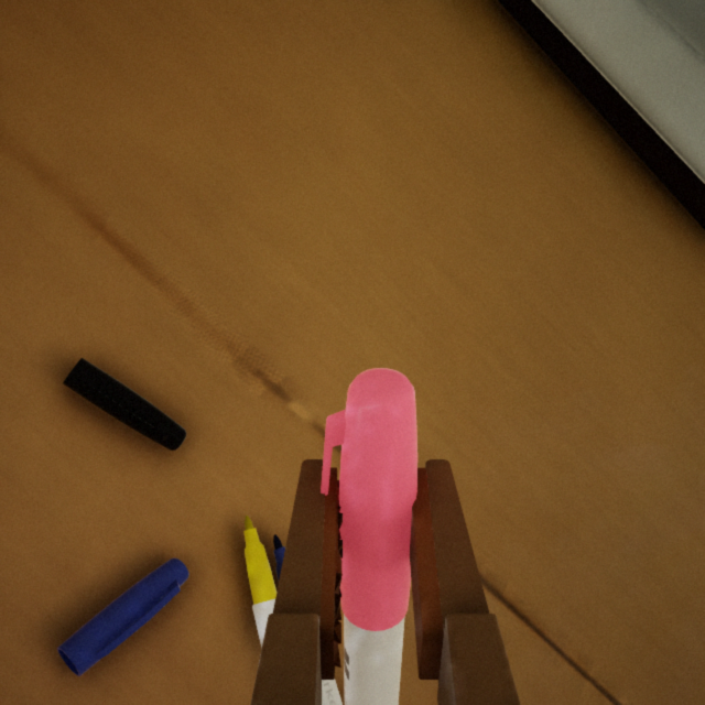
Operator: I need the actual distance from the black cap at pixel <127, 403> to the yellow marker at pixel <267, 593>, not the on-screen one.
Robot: Approximately 9.6 cm.
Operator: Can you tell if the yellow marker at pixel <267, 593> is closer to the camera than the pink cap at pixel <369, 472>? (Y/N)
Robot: N
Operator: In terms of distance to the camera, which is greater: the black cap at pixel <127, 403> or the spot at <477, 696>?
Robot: Looks like the black cap at pixel <127, 403>.
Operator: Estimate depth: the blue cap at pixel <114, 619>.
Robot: Looks like 29.0 cm.
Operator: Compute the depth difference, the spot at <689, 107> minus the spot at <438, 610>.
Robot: Something like 41.2 cm.
